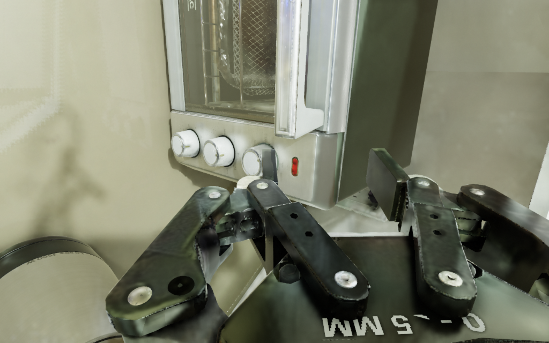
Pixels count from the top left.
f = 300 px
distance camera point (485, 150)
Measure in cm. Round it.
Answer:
54
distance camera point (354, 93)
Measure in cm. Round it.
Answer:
31
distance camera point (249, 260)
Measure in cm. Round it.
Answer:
56
